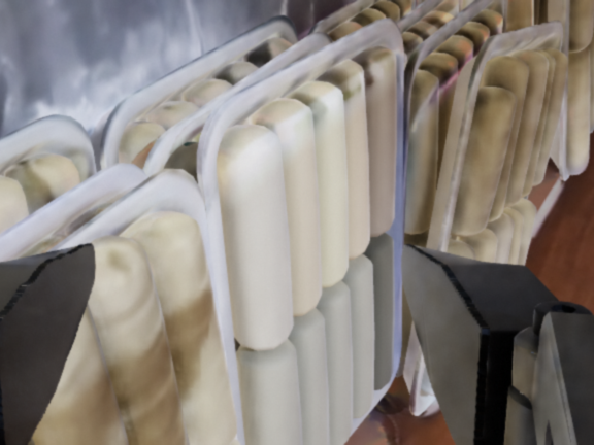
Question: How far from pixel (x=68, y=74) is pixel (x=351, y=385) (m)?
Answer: approximately 0.183 metres

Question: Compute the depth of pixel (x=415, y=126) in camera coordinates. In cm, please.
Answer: approximately 40.7 centimetres

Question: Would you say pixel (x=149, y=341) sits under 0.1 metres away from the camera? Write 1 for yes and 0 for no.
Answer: 0

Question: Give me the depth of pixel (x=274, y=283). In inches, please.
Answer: approximately 11.8 inches

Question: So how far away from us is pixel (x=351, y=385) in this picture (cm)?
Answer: approximately 38.2 centimetres

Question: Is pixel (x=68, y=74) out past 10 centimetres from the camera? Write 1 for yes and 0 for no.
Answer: 1

